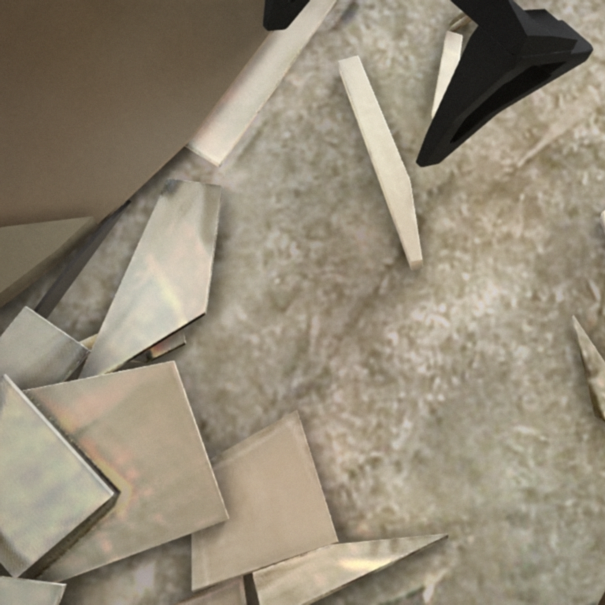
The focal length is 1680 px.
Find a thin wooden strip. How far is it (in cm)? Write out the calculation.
Pixel: (393, 164)
Opposite edges: (349, 57), (422, 257)
Size in pixels = sqrt((422 - 349)^2 + (257 - 57)^2) = 213 px
Actual size: about 11.3 cm
Depth = focal length * actual size / size in pixels = 1680 * 11.3 / 213 = 89.1 cm
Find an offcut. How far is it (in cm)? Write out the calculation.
Pixel: (168, 266)
Opposite edges: (137, 356), (214, 184)
Size in pixels = sqrt((214 - 137)^2 + (356 - 184)^2) = 188 px
Actual size: about 9.8 cm
Depth = focal length * actual size / size in pixels = 1680 * 9.8 / 188 = 87.6 cm
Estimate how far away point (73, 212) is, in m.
0.856
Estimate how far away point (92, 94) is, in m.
0.873
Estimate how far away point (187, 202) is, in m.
0.860
